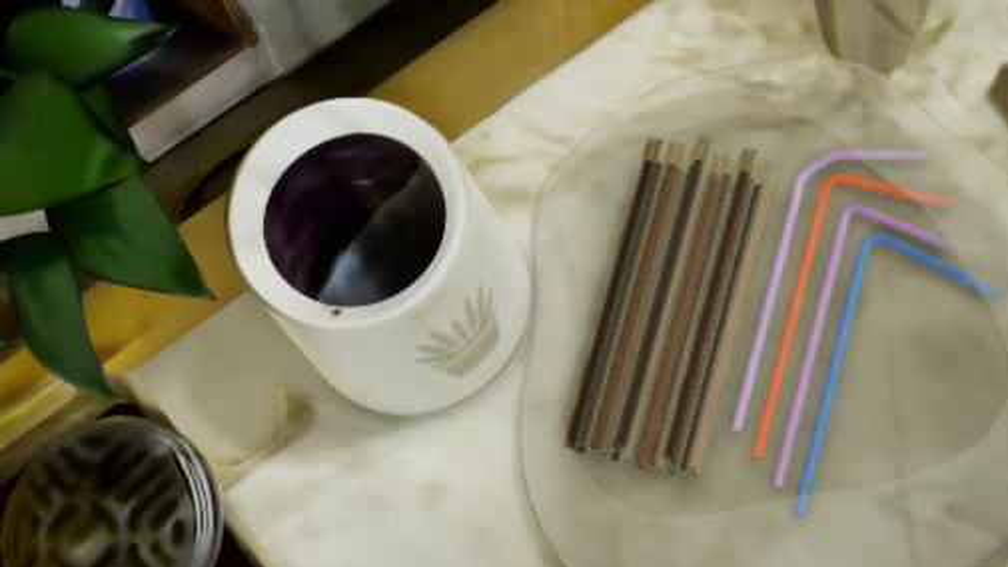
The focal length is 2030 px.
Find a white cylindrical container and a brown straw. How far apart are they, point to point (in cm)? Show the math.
White cylindrical container: pixel (416, 258), depth ~ 122.7 cm
Brown straw: pixel (639, 382), depth ~ 120.0 cm
Gap in the image plane ~ 15.7 cm
Depth gap = 122.7 - 120.0 = 2.7 cm
Total distance = sqrt(gap in the image plane**2 + depth gap**2) = sqrt(15.7**2 + 2.7**2) = 15.9 cm
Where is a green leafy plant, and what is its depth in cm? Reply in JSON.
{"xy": [66, 118], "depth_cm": 72.5}
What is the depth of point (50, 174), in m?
0.732
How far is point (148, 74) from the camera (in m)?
1.089
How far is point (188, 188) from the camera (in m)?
1.133
